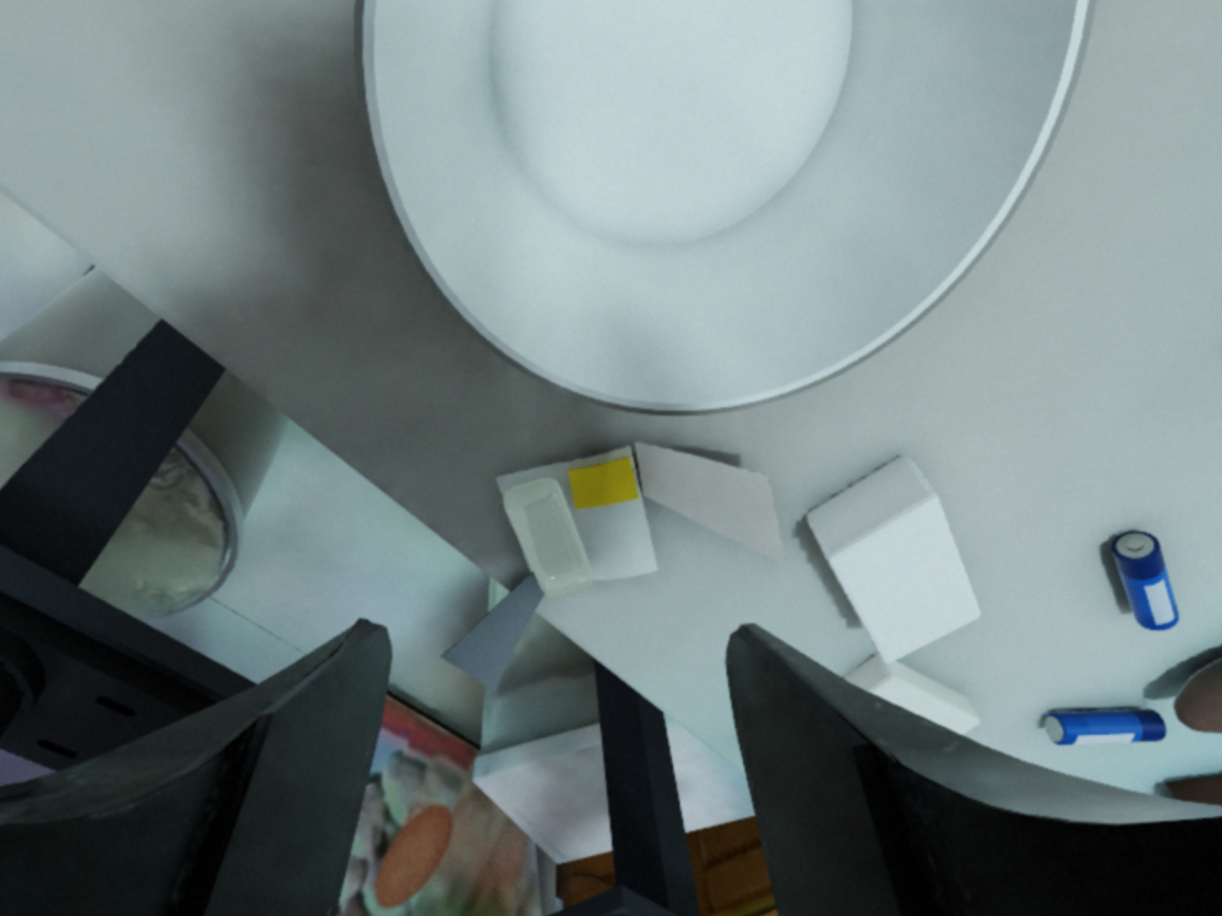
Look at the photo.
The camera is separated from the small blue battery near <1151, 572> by 260 millimeters.
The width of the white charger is 38 millimeters.
